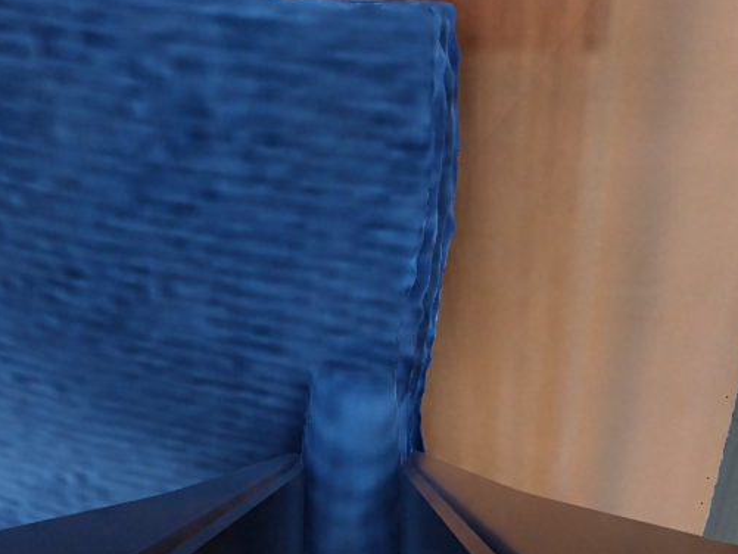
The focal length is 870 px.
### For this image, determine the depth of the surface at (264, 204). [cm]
roughly 7.2 cm

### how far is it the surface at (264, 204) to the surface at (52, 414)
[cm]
roughly 3.5 cm

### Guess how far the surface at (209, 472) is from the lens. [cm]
roughly 9.1 cm

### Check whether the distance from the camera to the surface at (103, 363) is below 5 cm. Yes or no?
no

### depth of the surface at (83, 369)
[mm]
roughly 84 mm

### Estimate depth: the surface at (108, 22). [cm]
roughly 6.5 cm

